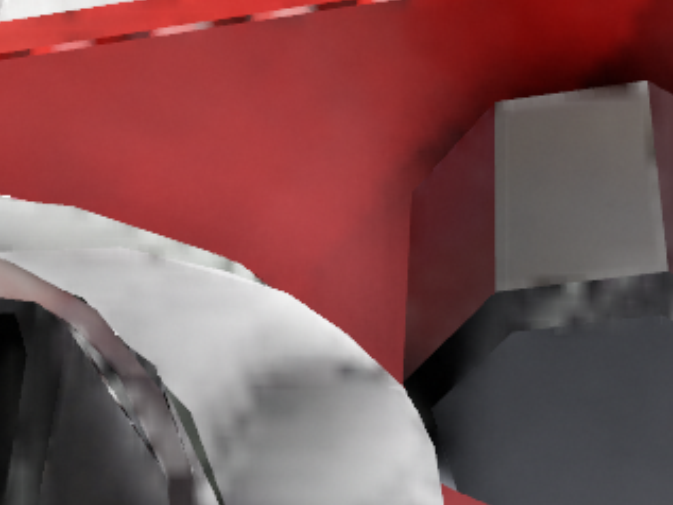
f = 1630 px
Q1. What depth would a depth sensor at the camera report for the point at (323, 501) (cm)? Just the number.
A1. 7.1

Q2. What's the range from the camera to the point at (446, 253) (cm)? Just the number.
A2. 9.0

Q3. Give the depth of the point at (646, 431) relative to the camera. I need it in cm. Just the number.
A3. 8.7

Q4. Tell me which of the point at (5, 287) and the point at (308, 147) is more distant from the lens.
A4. point at (308, 147)

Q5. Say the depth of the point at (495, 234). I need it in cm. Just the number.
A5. 8.6

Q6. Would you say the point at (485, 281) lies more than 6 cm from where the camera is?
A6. Yes.

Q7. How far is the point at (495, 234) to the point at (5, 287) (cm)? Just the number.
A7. 3.1

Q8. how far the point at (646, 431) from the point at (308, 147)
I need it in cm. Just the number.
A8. 3.0

